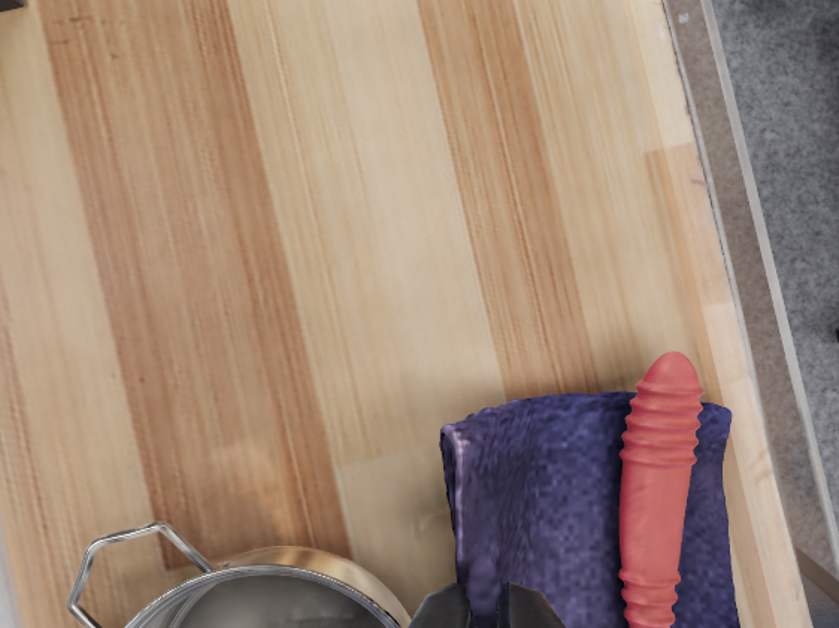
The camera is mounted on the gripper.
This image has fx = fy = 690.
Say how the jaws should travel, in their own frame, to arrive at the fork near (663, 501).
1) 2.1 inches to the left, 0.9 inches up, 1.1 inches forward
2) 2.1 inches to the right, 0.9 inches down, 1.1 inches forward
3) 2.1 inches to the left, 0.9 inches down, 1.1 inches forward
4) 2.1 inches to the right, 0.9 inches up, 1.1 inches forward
4)
